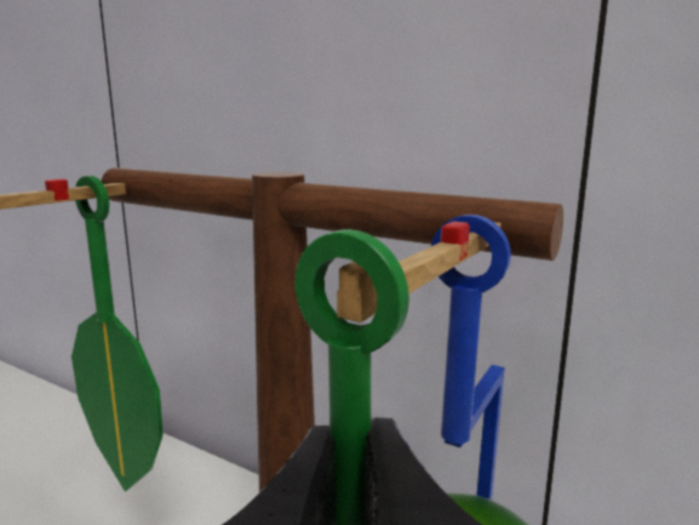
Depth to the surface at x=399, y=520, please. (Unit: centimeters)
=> 7.4 cm.
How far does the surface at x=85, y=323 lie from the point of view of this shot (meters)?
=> 0.303 m from the camera.
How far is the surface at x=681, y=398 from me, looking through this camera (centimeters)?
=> Its depth is about 27.8 cm.
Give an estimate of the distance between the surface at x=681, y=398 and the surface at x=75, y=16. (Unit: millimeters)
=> They're about 551 mm apart.
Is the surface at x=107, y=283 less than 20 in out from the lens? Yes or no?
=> Yes.
